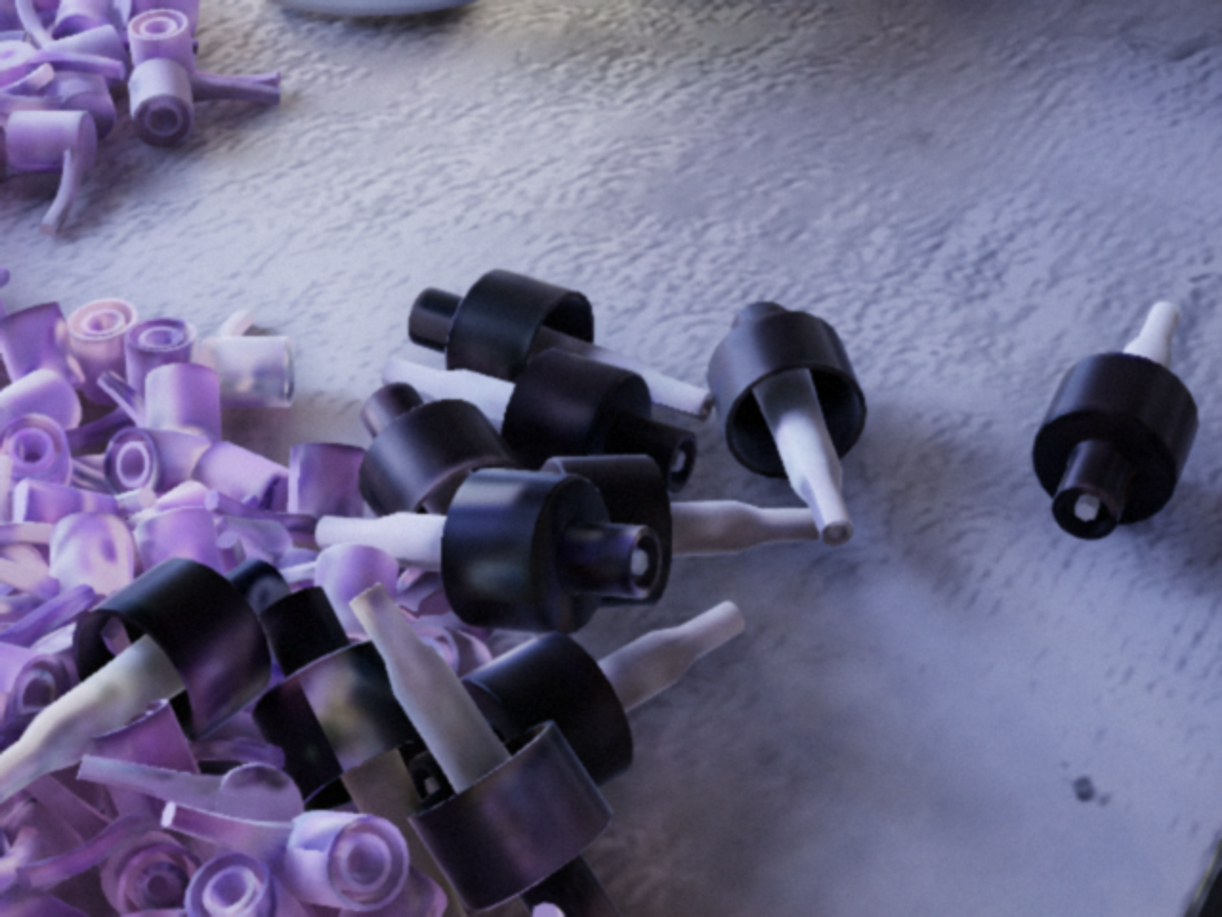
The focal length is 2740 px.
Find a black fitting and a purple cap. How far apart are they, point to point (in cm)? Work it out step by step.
Black fitting: at (531, 577), depth: about 50.3 cm
Purple cap: at (363, 853), depth: about 46.1 cm
Offset across the image: about 5.2 cm
Depth offset = 50.3 - 46.1 = 4.2 cm
Straight-line distance = sqrt(offset across the image^2 + depth offset^2) = sqrt(5.2^2 + 4.2^2) = 6.7 cm
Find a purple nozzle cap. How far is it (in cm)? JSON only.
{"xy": [157, 85], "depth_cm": 69.5}
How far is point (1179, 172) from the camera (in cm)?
67.3
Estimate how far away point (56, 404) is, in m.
0.597
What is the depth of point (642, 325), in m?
0.633
